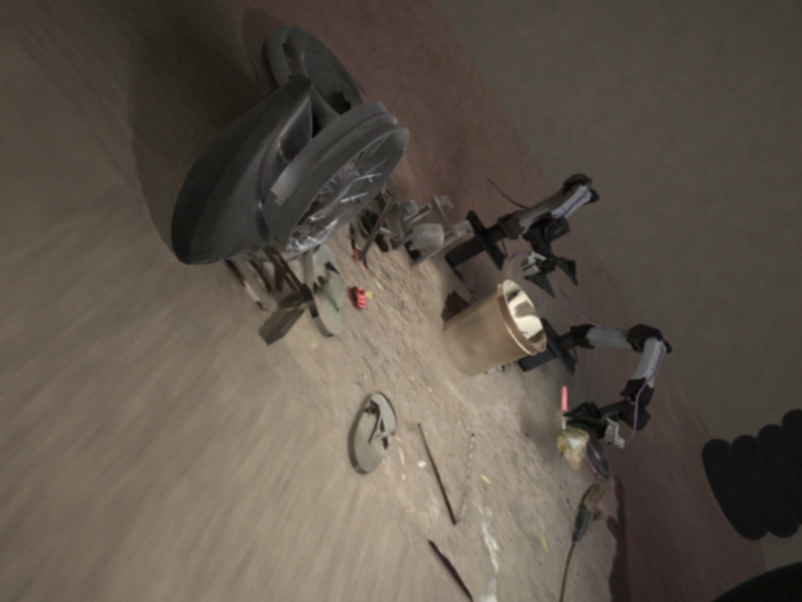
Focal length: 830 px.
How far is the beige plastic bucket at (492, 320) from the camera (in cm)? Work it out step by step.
True span ~ 21.8 cm
Edge pixels: (477, 301), (507, 362)
Apparent span = sqrt((507 - 477)**2 + (362 - 301)**2) = 68 px
Distance = focal length * true span / apparent span = 830 * 21.8 / 68 = 266.1 cm
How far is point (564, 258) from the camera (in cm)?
249.3
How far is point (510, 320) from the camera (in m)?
2.531
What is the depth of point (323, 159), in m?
1.831
